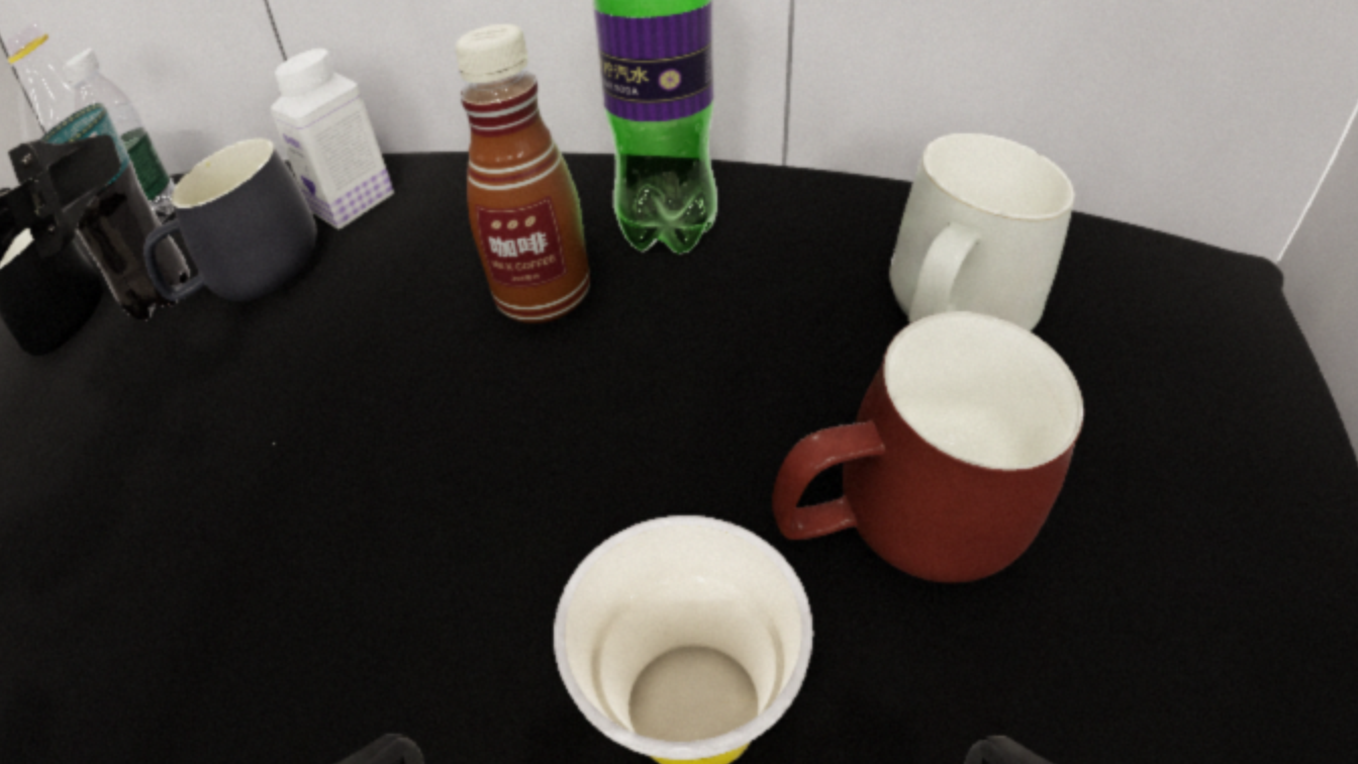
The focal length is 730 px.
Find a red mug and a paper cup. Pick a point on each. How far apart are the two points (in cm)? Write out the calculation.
Red mug: at (975, 490), depth: about 24.5 cm
Paper cup: at (671, 619), depth: about 26.4 cm
Offset in the image plane: about 11.6 cm
Depth offset = 26.4 - 24.5 = 1.9 cm
Total distance = sqrt(offset in the image plane^2 + depth offset^2) = sqrt(11.6^2 + 1.9^2) = 11.8 cm
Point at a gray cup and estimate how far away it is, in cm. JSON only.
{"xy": [247, 223], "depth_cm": 37.9}
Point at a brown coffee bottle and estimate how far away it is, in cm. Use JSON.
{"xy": [504, 191], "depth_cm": 32.6}
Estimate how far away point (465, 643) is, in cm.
29.4
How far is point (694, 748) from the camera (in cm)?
18.4
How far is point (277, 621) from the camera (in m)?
0.296
